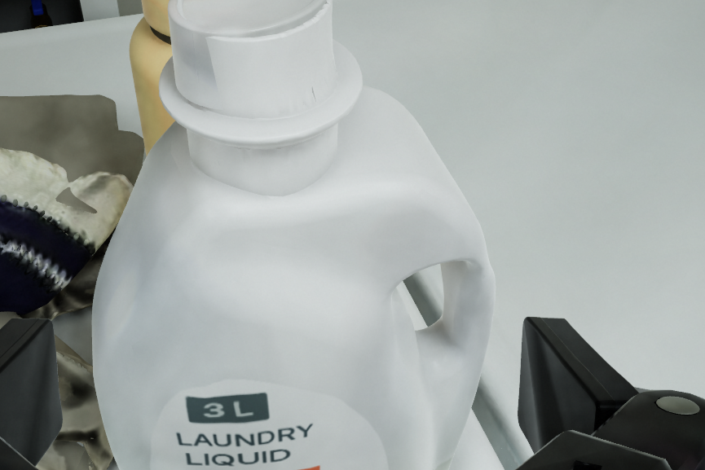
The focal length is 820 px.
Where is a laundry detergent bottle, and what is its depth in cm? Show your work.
Location: (289, 395)
Endpoints: (111, 238), (488, 256)
Apparent span = √((488 - 111)² + (256 - 238)²) = 377 px
Physical span ≈ 15.0 cm
Depth = focal length × physical span / apparent span = 820 × 15.0 / 377 = 32.6 cm
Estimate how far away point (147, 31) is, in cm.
42.5
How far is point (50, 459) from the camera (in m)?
0.470
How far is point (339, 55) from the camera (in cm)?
28.8
